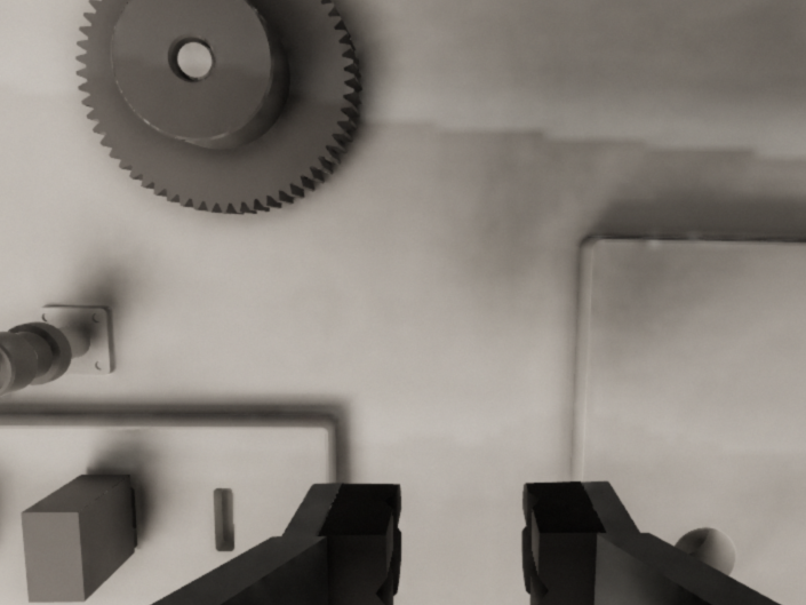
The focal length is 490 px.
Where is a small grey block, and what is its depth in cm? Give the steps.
Position in the image: (86, 520)
Edge pixels: (76, 478), (83, 601)
Size in the image = sqrt((83 - 76)^2 + (601 - 478)^2) = 123 px
Real size: about 2.7 cm
Distance = focal length * real size / size in the image = 490 * 2.7 / 123 = 10.8 cm
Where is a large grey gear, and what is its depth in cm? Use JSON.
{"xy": [151, 108], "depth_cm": 10.2}
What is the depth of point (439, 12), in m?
0.121
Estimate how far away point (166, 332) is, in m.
0.128
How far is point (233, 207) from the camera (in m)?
0.118
